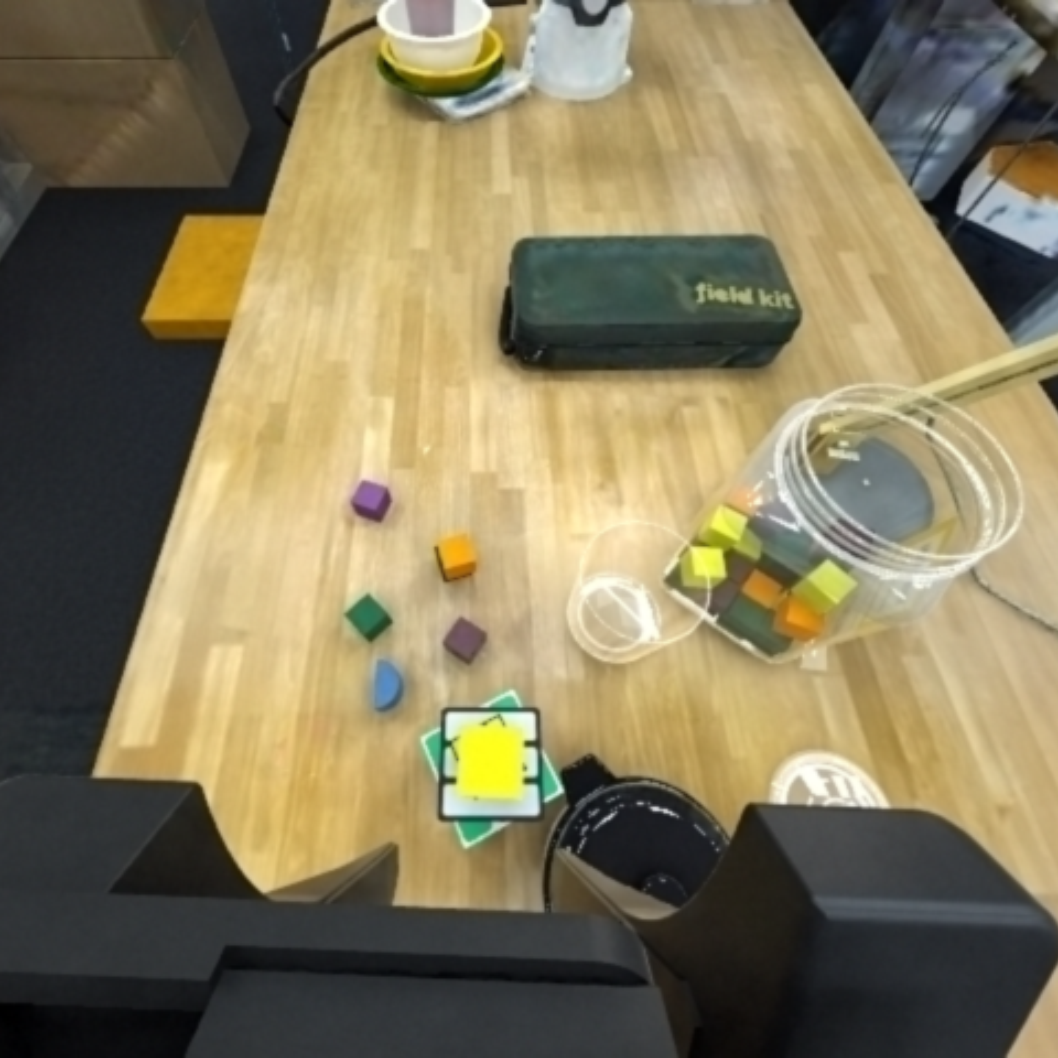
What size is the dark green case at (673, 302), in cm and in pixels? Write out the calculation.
Actual size ≈ 29.8 cm
Endpoints: (502, 304), (797, 301)
Size in the image = √((797 − 502)² + (304 − 301)²) = 295 px
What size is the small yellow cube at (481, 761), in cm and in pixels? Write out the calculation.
Actual size ≈ 2.5 cm
Endpoints: (458, 760), (521, 763)
Size in the image = √((521 − 458)² + (763 − 760)²) = 63 px
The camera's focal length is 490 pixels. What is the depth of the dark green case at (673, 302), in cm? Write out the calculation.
Depth = focal length × actual size / size in the image = 490 × 29.8 / 295 = 49.5 cm
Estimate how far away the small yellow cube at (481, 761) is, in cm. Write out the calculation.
Depth = focal length × actual size / size in the image = 490 × 2.5 / 63 = 19.4 cm
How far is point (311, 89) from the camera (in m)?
0.81
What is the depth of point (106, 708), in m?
1.05
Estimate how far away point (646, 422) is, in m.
0.52
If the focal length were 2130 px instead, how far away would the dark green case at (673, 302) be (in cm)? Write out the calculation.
Depth = focal length × actual size / size in the image = 2130 × 29.8 / 295 = 215.2 cm
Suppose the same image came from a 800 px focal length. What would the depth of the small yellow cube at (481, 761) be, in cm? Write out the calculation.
Depth = focal length × actual size / size in the image = 800 × 2.5 / 63 = 31.7 cm
